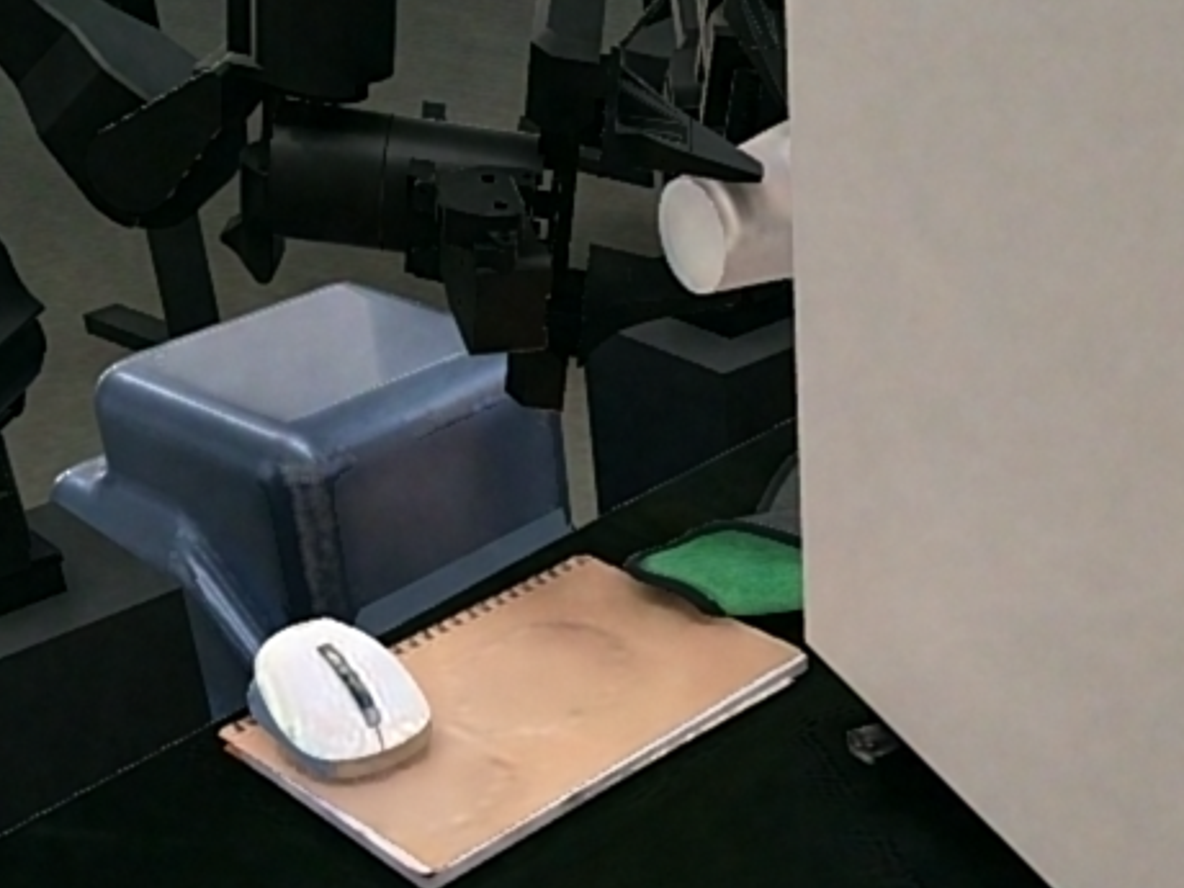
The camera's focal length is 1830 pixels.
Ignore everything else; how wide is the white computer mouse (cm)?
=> 5.7
